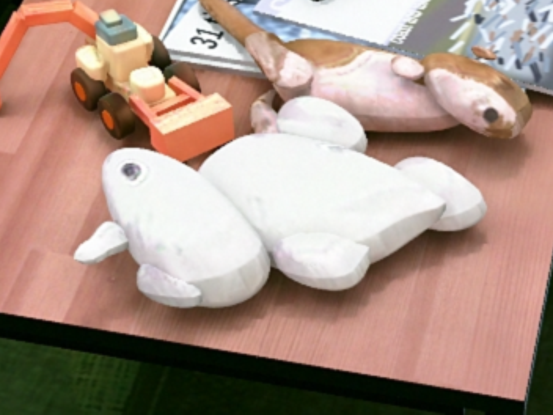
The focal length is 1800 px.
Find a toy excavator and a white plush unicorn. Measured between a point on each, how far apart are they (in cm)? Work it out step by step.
Toy excavator: pixel (203, 123), depth: about 128.2 cm
White plush unicorn: pixel (277, 205), depth: about 117.8 cm
Gap in the image plane: about 7.6 cm
Depth gap = 128.2 - 117.8 = 10.4 cm
Total distance = sqrt(gap in the image plane^2 + depth gap^2) = sqrt(7.6^2 + 10.4^2) = 12.9 cm
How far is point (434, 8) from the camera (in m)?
1.386
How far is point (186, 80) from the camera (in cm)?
131.0
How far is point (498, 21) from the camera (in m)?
1.372
